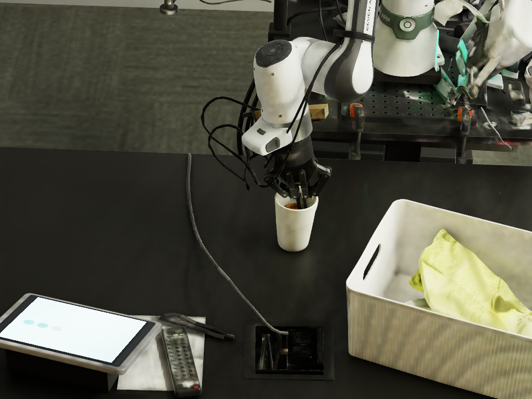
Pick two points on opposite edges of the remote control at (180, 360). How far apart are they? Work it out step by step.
Real span ≈ 4.6 cm
Opposite edges: (168, 364), (193, 358)
Span in pixels = √((193 − 168)² + (364 − 358)²) = 26 px
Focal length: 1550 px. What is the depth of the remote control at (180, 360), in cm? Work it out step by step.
Distance from the camera = focal length × real span / span in pixels = 1550 × 4.6 / 26 = 274.2 cm
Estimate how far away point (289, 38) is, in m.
3.589
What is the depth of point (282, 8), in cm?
356.1
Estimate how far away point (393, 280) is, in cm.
292.6
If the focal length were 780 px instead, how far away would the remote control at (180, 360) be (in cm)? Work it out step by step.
Distance from the camera = focal length × real span / span in pixels = 780 × 4.6 / 26 = 138.0 cm
